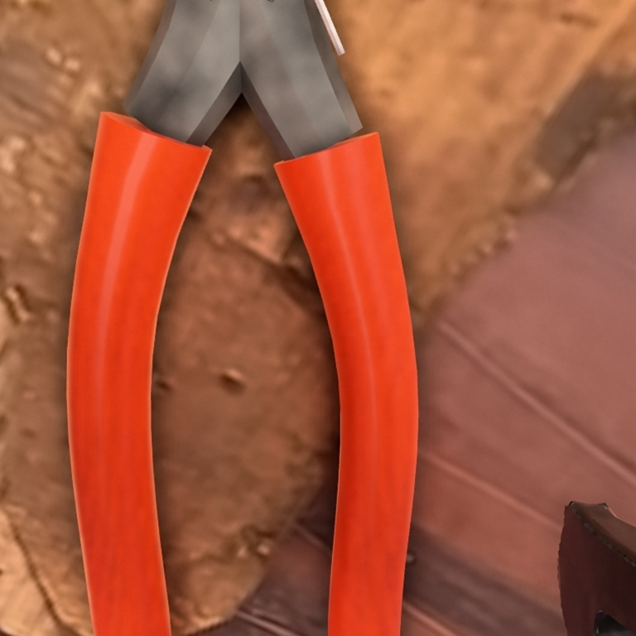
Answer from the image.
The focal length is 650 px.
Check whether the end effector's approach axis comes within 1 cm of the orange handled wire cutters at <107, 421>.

no

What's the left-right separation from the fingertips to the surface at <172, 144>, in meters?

left: 0.012 m

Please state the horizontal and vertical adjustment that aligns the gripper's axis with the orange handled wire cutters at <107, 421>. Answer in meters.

left: 0.025 m, up: 0.011 m

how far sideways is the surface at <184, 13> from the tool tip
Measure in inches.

left: 0.4 in

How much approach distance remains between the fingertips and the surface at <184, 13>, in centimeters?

~2.2 cm

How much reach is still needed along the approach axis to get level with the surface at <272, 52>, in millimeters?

~21 mm

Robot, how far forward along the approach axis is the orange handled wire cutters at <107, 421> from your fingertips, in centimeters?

~1.4 cm

